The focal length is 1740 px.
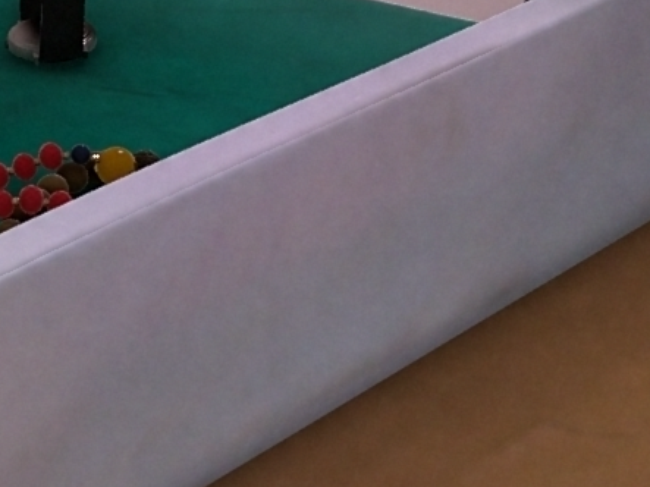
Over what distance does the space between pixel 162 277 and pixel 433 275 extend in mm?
120

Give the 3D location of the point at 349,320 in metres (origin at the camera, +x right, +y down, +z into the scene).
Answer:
(0.007, 0.023, 0.516)

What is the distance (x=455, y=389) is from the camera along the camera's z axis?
539 mm

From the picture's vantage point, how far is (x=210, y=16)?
30.79 inches

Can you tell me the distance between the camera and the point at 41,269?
41.2cm

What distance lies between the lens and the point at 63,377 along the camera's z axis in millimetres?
433

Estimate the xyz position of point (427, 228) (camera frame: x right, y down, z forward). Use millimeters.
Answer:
(31, -5, 527)

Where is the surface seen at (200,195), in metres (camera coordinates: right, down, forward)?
(-0.032, -0.012, 0.445)

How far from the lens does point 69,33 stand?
73.1cm

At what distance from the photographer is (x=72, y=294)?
424mm

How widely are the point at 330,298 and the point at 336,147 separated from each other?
0.049m

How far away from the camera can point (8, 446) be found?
428mm

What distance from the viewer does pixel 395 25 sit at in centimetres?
77.6

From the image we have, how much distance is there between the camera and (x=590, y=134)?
576mm
